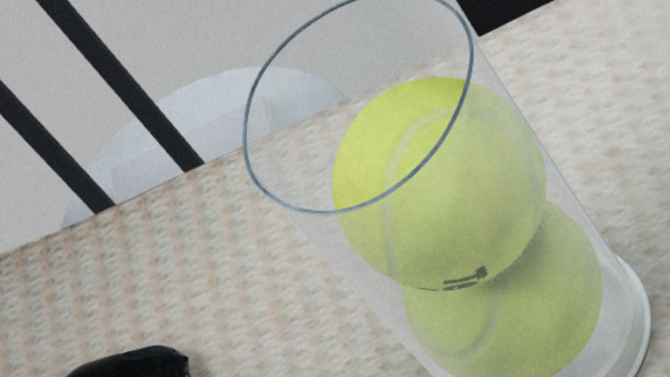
what is distance of the clear plastic cylinder at (531, 297) to the camera
Use cm. No need to be exact. Number only. -> 62
Tell me how far into the scene the spot at (373, 128) sits, measured from the camera. Use cm. No need to be exact. Number only. -> 61
How far into the scene is the spot at (477, 12), counting from the camera, in cm? No need to be exact. Number only. -> 95
